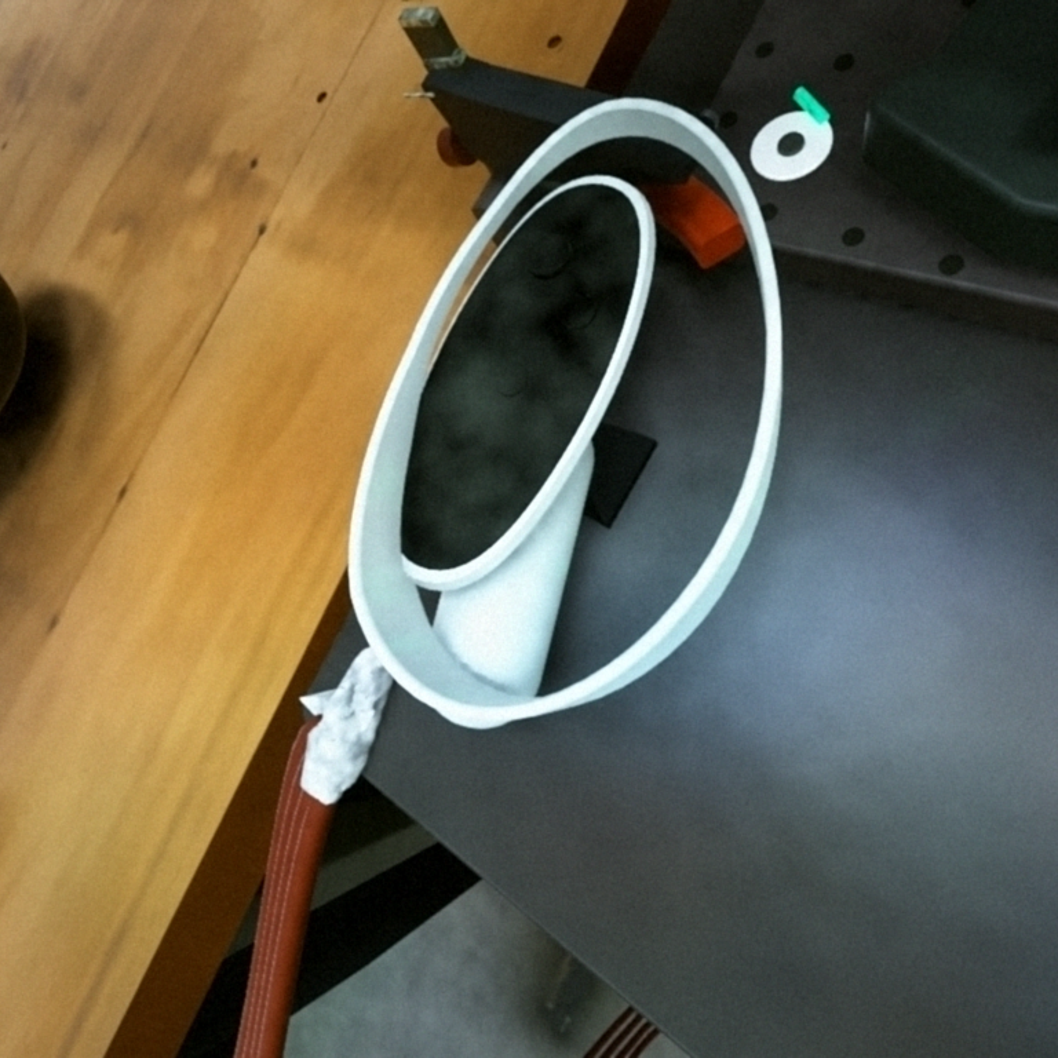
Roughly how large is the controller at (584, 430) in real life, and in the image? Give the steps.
Actual span ≈ 13.6 cm
Opposite edges: (454, 723), (716, 135)
Span in the image = √((716 − 454)² + (723 − 135)²) = 644 px
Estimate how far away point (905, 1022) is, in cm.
11.9
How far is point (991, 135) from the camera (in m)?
0.123
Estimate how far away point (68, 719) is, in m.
0.243
